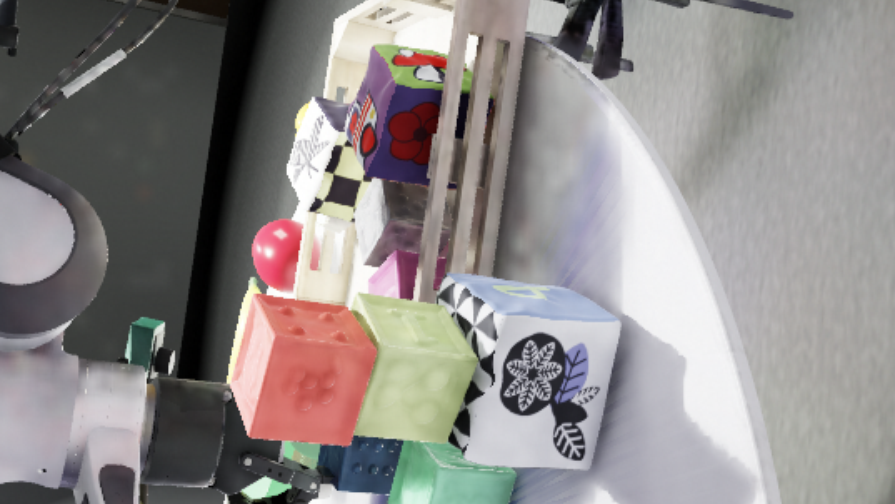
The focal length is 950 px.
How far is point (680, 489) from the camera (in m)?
0.45
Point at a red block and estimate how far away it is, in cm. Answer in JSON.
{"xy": [319, 381], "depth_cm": 46.0}
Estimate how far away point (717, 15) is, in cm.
207.9
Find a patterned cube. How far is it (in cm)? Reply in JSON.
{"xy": [539, 334], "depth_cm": 47.4}
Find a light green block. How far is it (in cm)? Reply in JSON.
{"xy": [430, 367], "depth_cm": 47.5}
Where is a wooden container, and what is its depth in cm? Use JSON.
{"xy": [479, 24], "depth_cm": 64.2}
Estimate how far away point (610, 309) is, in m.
0.52
